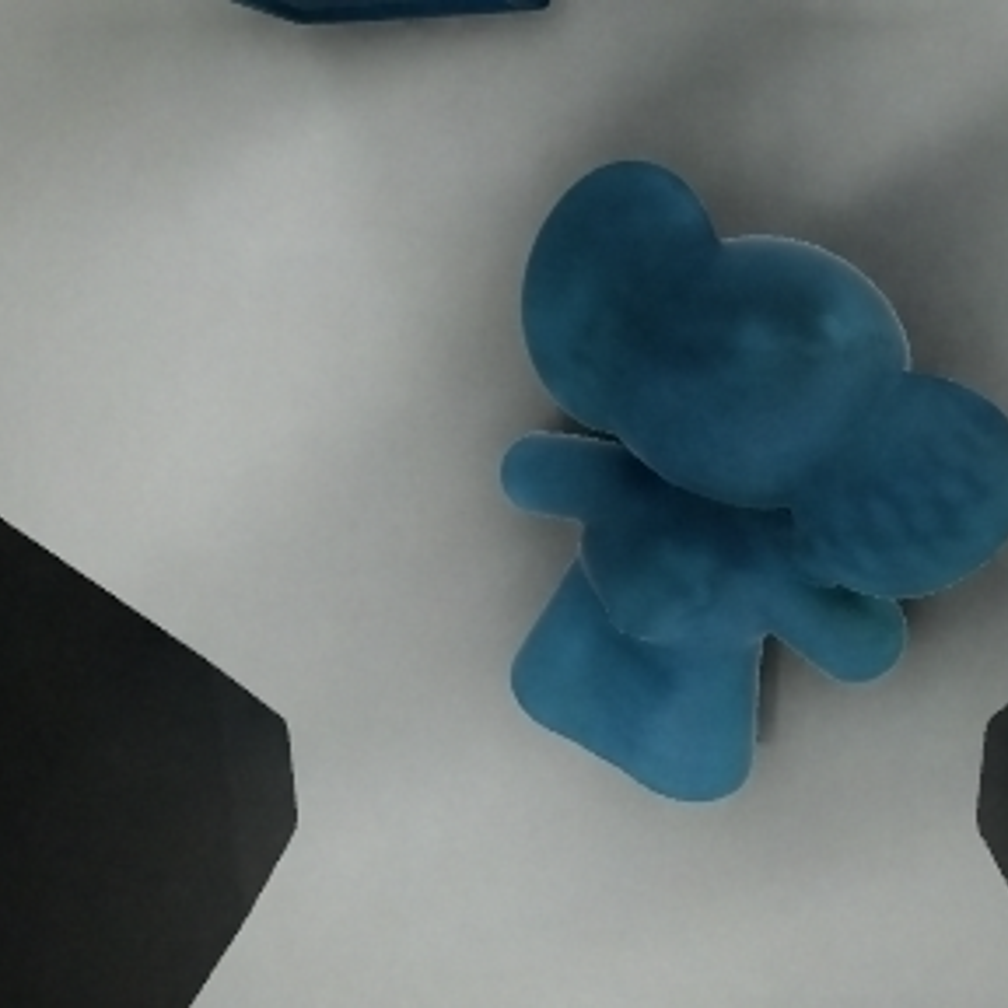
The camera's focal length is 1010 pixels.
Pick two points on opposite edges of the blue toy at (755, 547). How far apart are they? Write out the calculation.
Physical size ≈ 7.6 cm
Opposite edges: (525, 342), (892, 670)
Apparent size = √((892 − 525)² + (670 − 342)²) = 492 px
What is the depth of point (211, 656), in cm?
23.3
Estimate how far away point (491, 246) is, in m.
0.185
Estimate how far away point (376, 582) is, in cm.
21.1
